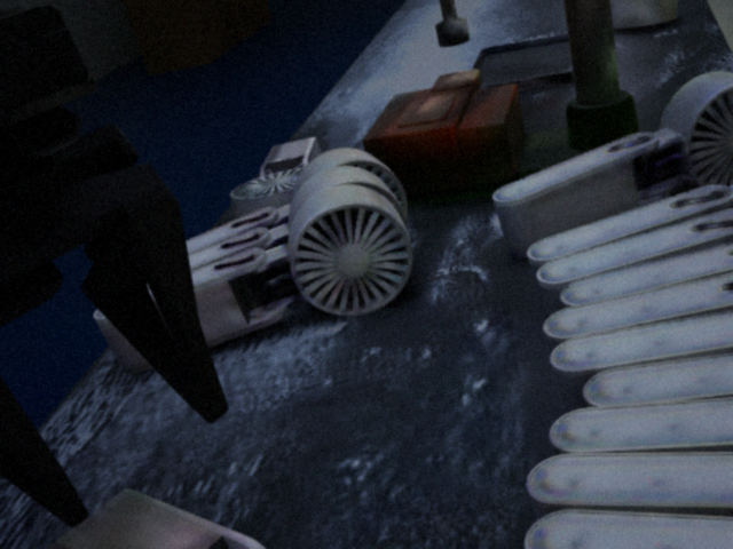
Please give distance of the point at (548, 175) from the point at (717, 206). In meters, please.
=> 0.114 metres
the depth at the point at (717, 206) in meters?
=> 0.405 metres
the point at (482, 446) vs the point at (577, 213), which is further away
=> the point at (577, 213)
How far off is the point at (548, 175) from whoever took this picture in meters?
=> 0.501 metres
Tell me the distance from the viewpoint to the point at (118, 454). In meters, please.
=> 0.422 metres
